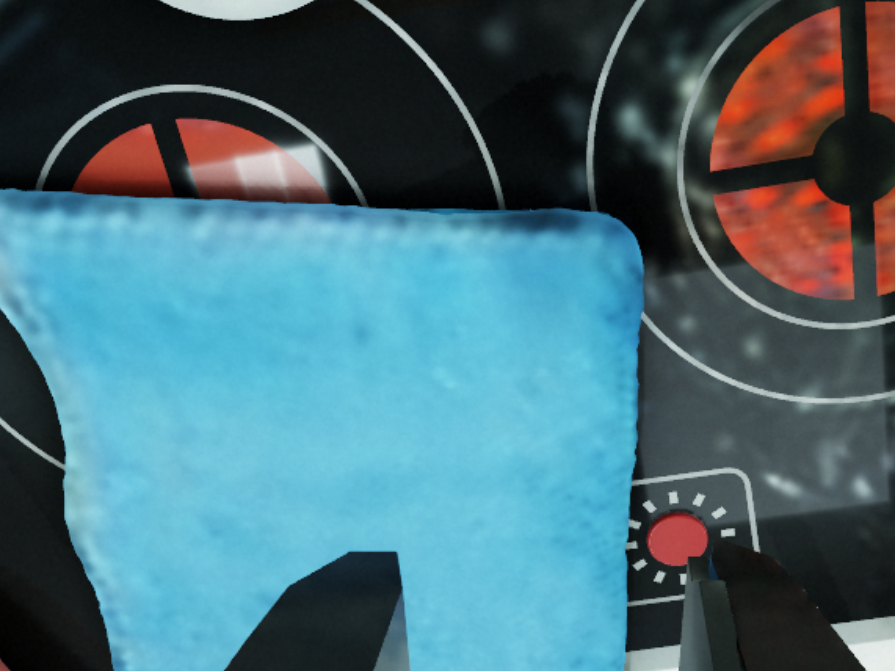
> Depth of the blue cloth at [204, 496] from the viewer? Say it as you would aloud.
One hundred seventy-four millimetres
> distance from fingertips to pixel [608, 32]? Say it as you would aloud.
Ninety millimetres
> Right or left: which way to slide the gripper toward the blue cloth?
Left
